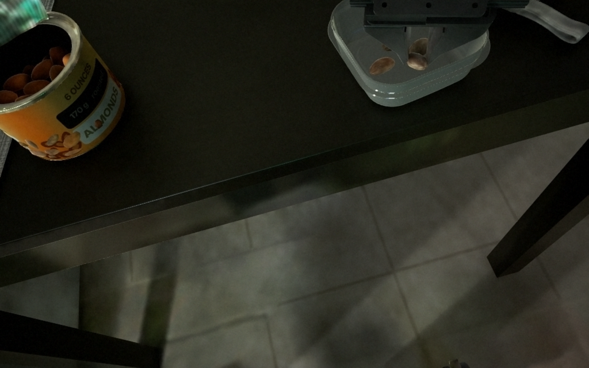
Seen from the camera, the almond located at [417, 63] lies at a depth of 27.4 cm.
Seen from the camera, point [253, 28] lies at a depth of 34.4 cm.
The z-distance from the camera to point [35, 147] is 29.3 cm.
